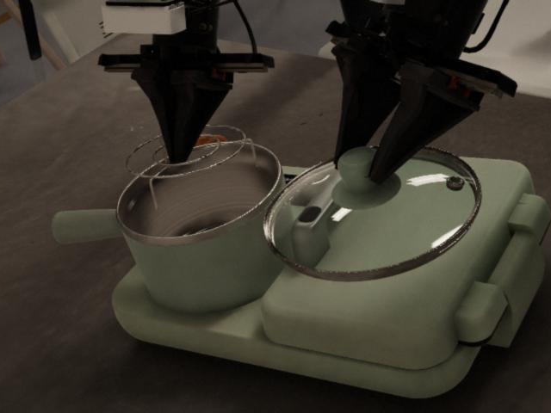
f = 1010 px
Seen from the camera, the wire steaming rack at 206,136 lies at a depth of 92.3 centimetres.
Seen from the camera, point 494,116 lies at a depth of 117.7 centimetres.
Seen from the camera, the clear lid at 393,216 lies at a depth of 68.5 centimetres.
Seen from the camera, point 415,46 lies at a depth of 68.2 centimetres.
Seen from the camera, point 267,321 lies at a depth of 83.8 centimetres.
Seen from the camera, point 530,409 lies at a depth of 79.4 centimetres.
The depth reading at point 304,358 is 83.6 centimetres.
